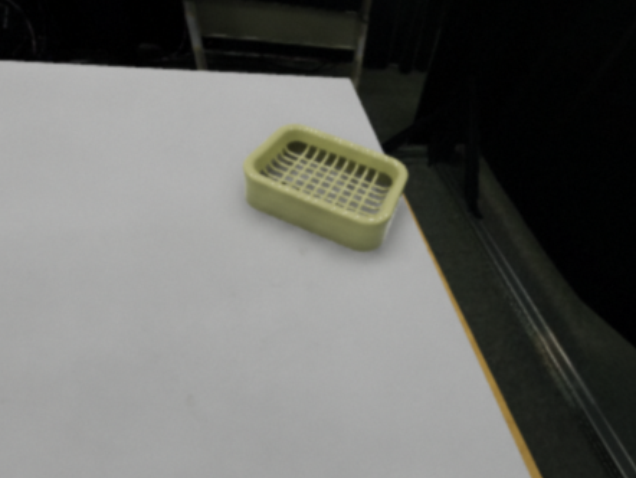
Would the soap dish at 320,221 go between two walls 200 mm apart?
Answer:
Yes.
